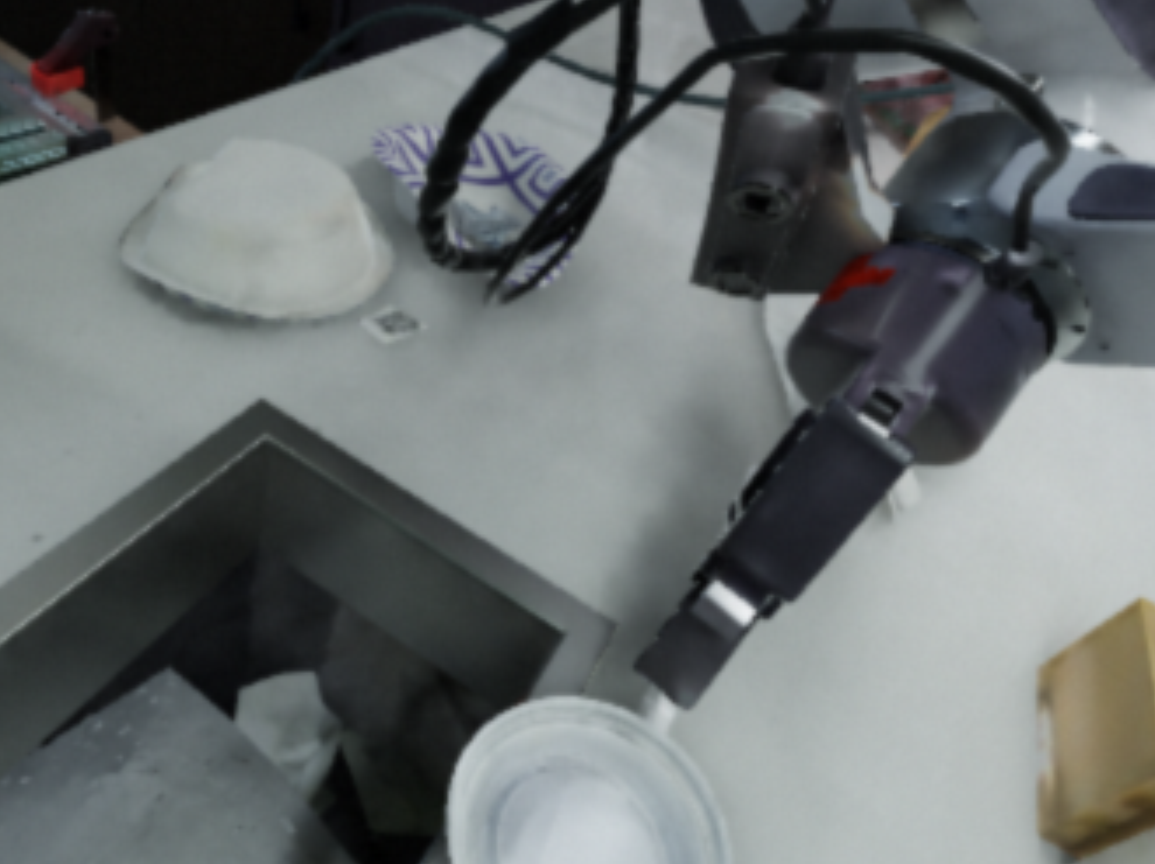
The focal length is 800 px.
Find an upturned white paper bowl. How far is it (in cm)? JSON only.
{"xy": [306, 232], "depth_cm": 40.5}
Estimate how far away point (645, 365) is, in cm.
46.2
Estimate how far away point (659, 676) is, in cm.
25.7
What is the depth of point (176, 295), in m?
0.390
